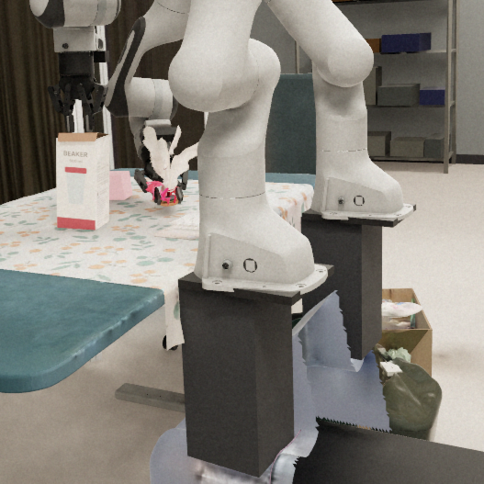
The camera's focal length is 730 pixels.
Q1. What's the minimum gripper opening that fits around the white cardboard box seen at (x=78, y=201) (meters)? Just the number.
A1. 0.12

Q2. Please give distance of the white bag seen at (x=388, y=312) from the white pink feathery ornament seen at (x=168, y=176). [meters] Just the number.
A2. 0.84

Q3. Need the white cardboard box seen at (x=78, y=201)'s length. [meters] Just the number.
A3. 0.21

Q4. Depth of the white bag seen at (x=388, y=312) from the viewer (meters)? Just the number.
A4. 2.11

